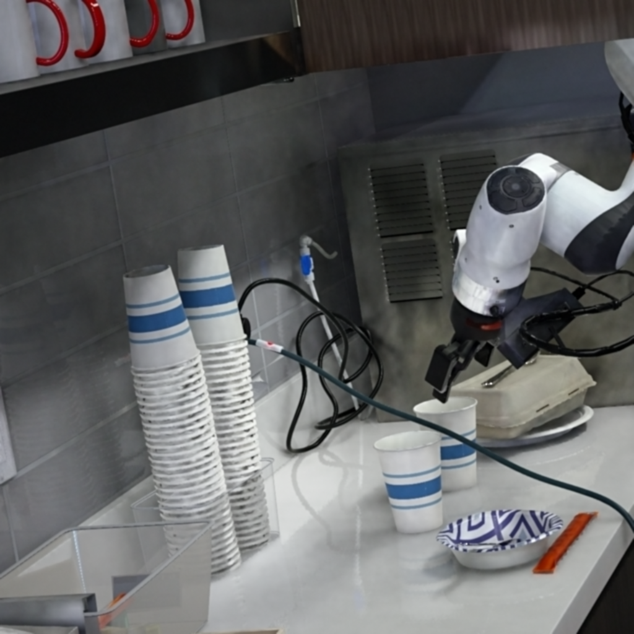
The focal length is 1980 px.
**Question:** Is the patterned paper cup at 413,496 nearer than 5 ft to the camera or not?
**Answer:** no

**Question:** Report the depth value at point 94,91. Give it in feet. Number only.
**Answer:** 6.0

**Question:** Tell me how far into the scene point 383,208 sits, measured from the camera. Give it in feet. Number only.
**Answer:** 10.2

**Question:** Depth to point 432,360, please. Give it in feet. Number only.
**Answer:** 8.1

